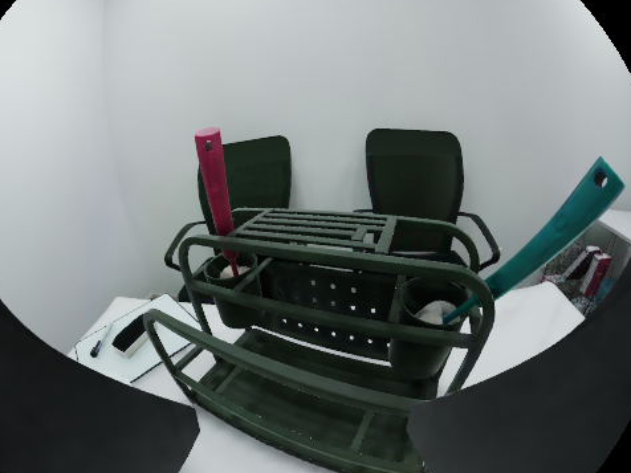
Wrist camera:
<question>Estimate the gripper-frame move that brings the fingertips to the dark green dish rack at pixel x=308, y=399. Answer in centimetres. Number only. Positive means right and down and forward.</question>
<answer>1.3, 17.3, 25.3</answer>
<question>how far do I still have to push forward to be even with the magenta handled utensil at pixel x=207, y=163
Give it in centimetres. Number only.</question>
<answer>13.2</answer>
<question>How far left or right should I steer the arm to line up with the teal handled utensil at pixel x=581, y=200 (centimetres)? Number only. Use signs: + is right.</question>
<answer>15.2</answer>
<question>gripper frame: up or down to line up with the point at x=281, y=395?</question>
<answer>down</answer>
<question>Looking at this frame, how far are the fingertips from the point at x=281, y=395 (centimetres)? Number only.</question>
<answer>31.5</answer>
